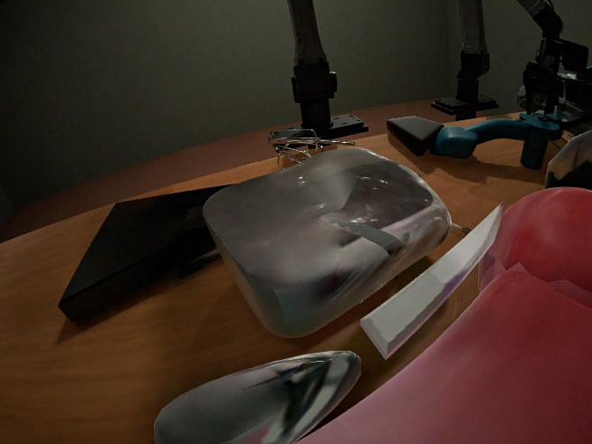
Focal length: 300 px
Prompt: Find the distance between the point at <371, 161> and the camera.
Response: In this image, the depth of the point at <371, 161> is roughly 0.31 meters.

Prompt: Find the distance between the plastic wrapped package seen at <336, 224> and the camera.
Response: In this image, the depth of the plastic wrapped package seen at <336, 224> is roughly 0.22 meters.

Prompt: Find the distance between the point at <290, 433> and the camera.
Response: In this image, the depth of the point at <290, 433> is roughly 0.15 meters.

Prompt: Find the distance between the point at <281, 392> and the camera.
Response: In this image, the depth of the point at <281, 392> is roughly 0.16 meters.

